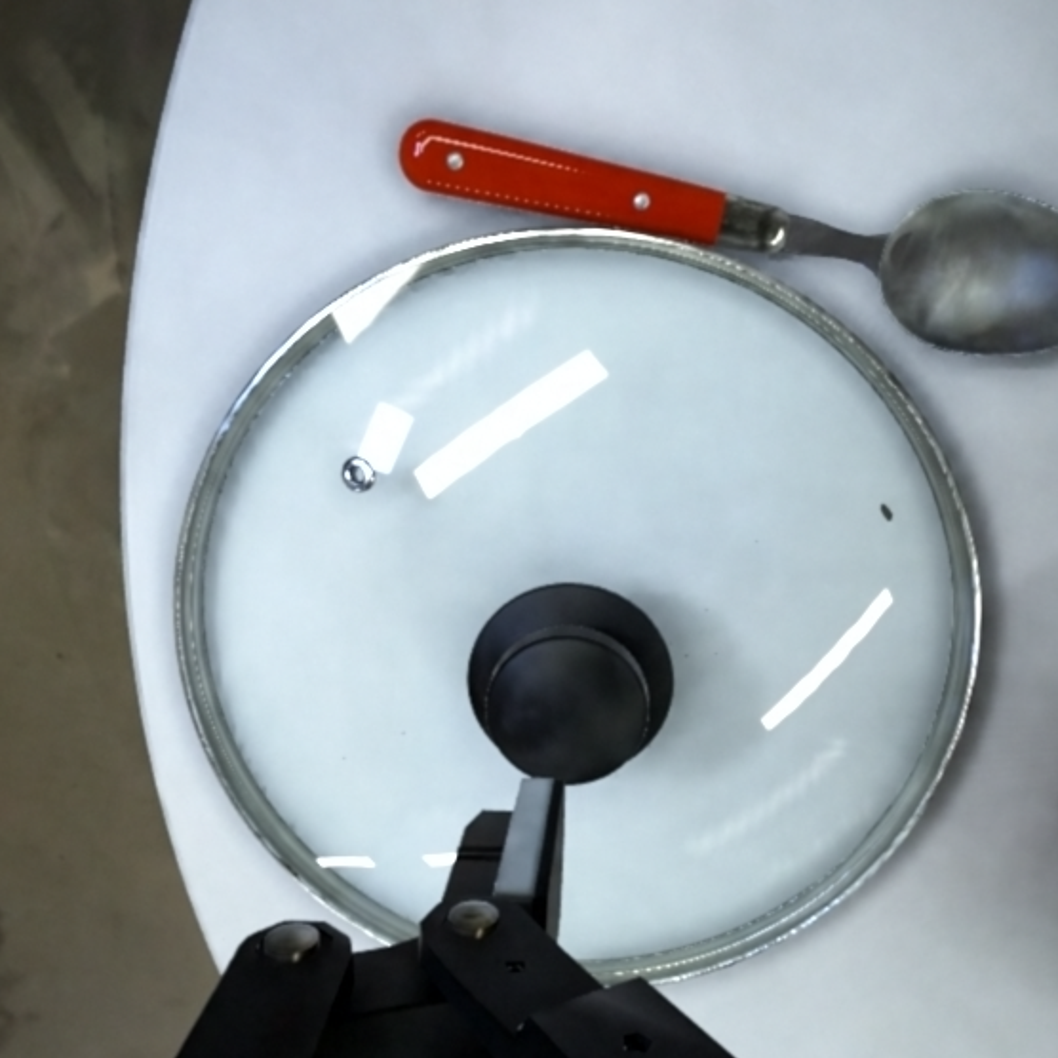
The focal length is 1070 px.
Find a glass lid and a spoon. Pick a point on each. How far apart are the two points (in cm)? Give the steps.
Glass lid: pixel (484, 486), depth: about 29.6 cm
Spoon: pixel (1047, 286), depth: about 28.7 cm
Gap across the image: about 16.0 cm
Depth gap = 29.6 - 28.7 = 0.9 cm
Distance = sqrt(gap across the image^2 + depth gap^2) = sqrt(16.0^2 + 0.9^2) = 16.0 cm
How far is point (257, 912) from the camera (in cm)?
38.2
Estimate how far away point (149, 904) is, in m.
1.250
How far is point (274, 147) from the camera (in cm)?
29.2
